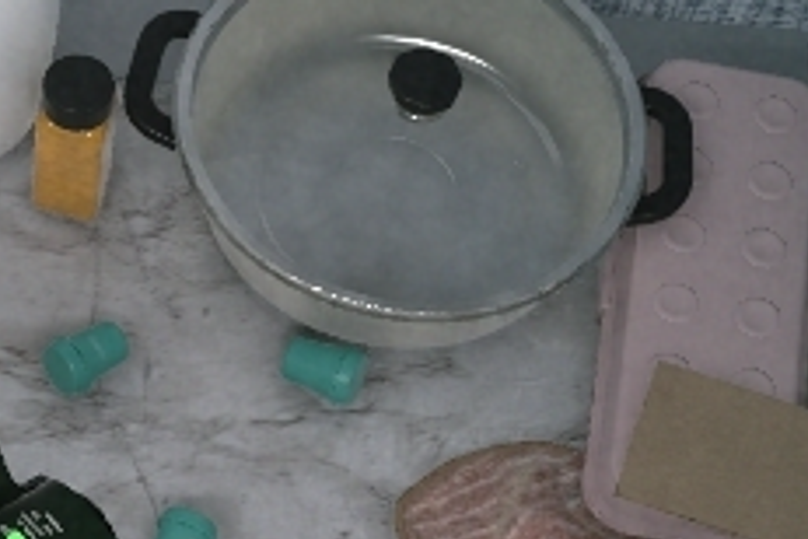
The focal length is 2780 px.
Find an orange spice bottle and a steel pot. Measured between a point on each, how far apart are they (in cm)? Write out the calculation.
Orange spice bottle: at (78, 169), depth ~ 159.5 cm
Steel pot: at (676, 138), depth ~ 159.9 cm
Gap in the image plane ~ 34.5 cm
Depth gap = 159.9 - 159.5 = 0.4 cm
Total distance = sqrt(gap in the image plane**2 + depth gap**2) = sqrt(34.5**2 + 0.4**2) = 34.5 cm
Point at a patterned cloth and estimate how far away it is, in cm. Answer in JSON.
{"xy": [498, 537], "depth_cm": 155.2}
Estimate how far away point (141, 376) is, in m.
1.597
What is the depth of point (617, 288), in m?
1.598
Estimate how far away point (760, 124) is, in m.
1.625
